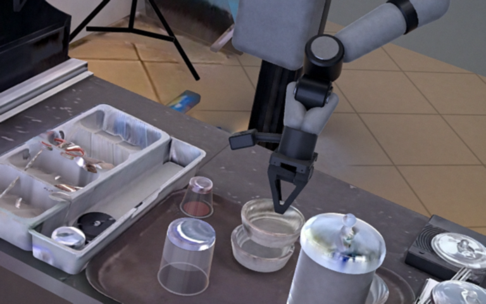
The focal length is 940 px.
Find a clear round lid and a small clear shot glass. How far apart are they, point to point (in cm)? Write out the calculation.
Clear round lid: pixel (454, 250), depth ≈ 160.2 cm
Small clear shot glass: pixel (194, 196), depth ≈ 160.0 cm
Gap across the image ≈ 45.1 cm
Depth gap = 160.2 − 160.0 = 0.2 cm
Distance = √(gap across the image² + depth gap²) = √(45.1² + 0.2²) = 45.1 cm
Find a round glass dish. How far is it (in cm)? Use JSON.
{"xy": [271, 234], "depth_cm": 146.2}
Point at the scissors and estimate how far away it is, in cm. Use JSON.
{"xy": [76, 149], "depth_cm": 165.5}
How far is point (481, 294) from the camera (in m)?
1.375
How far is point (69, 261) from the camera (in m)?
1.417
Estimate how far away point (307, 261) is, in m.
1.251
